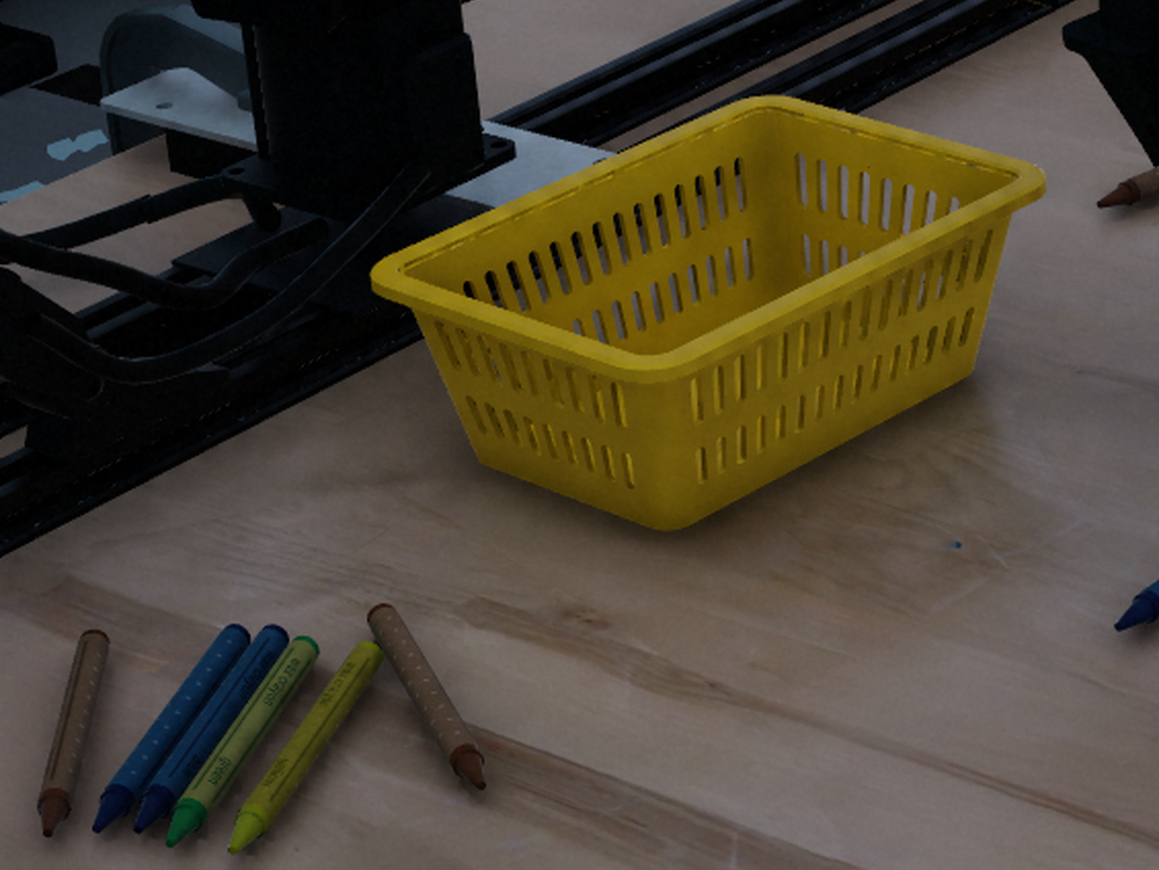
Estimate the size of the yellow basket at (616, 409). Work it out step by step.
Real size ≈ 17.2 cm
Edge pixels: (462, 424), (1038, 168)
Apparent size = sqrt((1038 - 462)^2 + (424 - 168)^2) = 630 px
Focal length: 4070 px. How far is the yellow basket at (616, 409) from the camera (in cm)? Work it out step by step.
Depth = focal length * real size / apparent size = 4070 * 17.2 / 630 = 111.1 cm
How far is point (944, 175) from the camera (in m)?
1.133
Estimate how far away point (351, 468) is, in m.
1.108
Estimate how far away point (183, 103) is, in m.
1.322
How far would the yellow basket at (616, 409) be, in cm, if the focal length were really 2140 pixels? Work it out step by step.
Depth = focal length * real size / apparent size = 2140 * 17.2 / 630 = 58.4 cm
